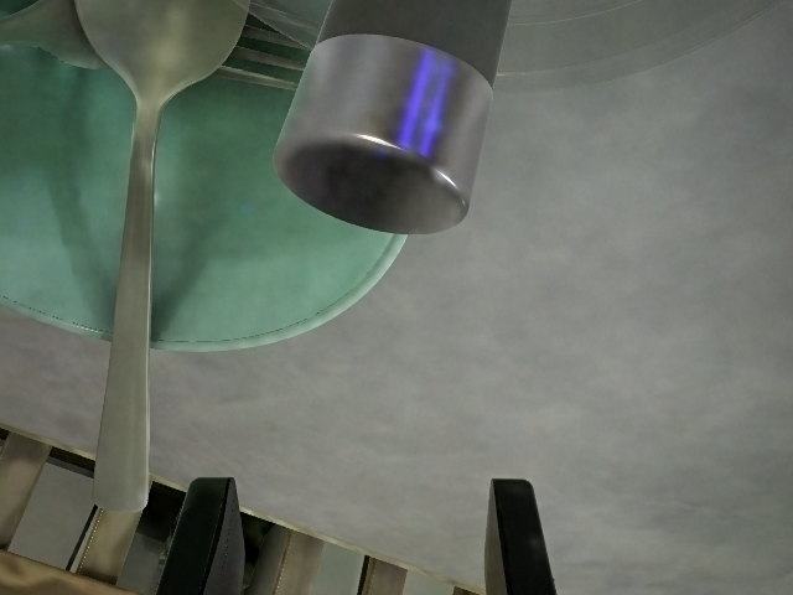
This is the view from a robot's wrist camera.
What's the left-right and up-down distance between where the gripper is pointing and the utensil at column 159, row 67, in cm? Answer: 5.1 to the left and 5.3 up
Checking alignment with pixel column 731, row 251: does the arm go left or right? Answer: right
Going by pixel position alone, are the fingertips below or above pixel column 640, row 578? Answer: above
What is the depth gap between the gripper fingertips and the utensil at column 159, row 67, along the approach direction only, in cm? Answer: 9.2
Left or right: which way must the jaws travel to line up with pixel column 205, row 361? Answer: left
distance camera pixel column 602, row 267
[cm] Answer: 27.7
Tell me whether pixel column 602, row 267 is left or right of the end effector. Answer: right
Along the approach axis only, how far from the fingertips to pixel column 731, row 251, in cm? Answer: 12.7
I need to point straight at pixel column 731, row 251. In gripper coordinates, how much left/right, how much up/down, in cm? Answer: 11.3 to the right and 1.4 down
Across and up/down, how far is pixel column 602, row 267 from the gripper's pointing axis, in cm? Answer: 7.5 to the right and 2.5 down
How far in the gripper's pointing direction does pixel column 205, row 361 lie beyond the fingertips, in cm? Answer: 18.7
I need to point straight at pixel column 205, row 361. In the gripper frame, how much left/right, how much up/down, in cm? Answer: 7.7 to the left and 9.8 down
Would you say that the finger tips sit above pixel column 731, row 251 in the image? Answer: no
